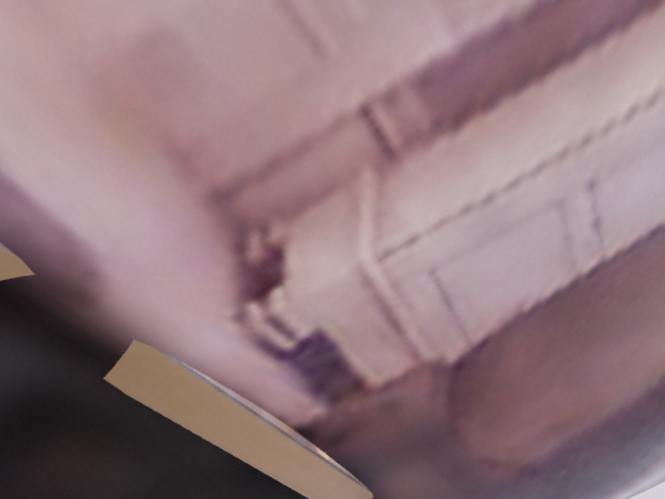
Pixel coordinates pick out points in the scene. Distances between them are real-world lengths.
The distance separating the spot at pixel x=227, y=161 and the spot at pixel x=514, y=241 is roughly 12.0cm.
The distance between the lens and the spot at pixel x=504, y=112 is 20.3cm.
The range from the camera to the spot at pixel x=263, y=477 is 30.1cm.
